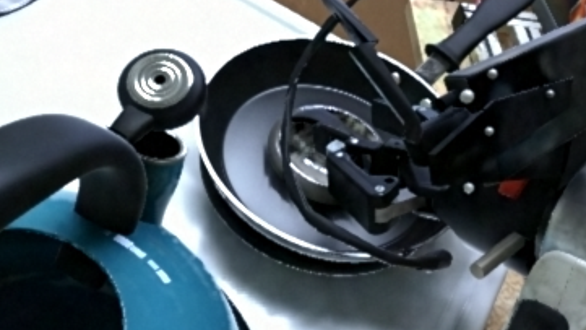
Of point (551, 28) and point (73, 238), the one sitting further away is point (551, 28).
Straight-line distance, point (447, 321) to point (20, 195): 0.30 meters.
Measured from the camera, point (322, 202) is 0.40 meters away.
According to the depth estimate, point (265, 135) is 0.44 meters from the camera.
